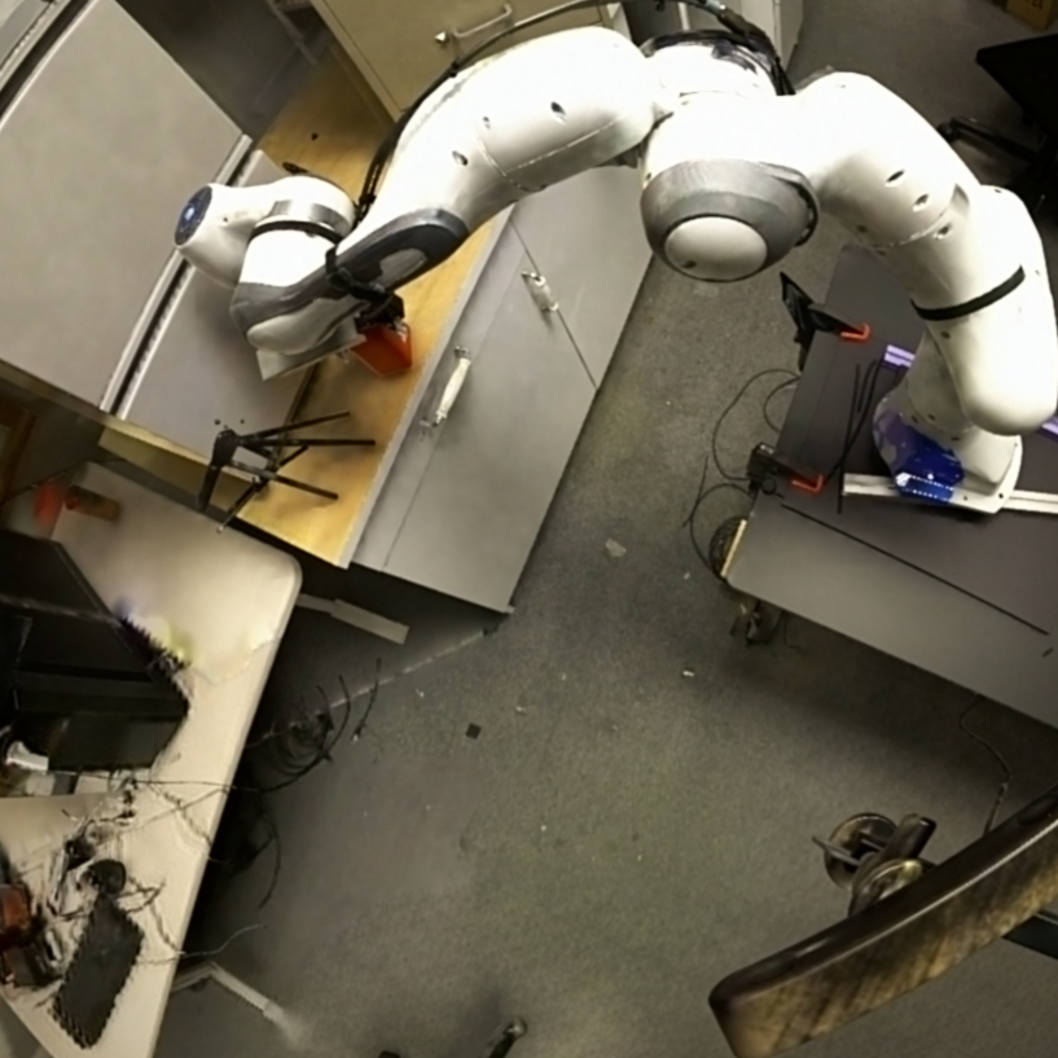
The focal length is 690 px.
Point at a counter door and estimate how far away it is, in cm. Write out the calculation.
Pixel: (523, 356)
Opposite edges: (442, 591), (559, 314)
Span in the image = sqrt((559 - 442)^2 + (591 - 314)^2) = 301 px
Real span: about 60.5 cm
Depth = focal length * real span / span in the image = 690 * 60.5 / 301 = 138.7 cm
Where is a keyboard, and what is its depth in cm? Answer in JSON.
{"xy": [105, 958], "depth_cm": 111.7}
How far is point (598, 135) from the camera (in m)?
0.397
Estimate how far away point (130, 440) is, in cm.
115.0
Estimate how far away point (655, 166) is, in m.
0.405
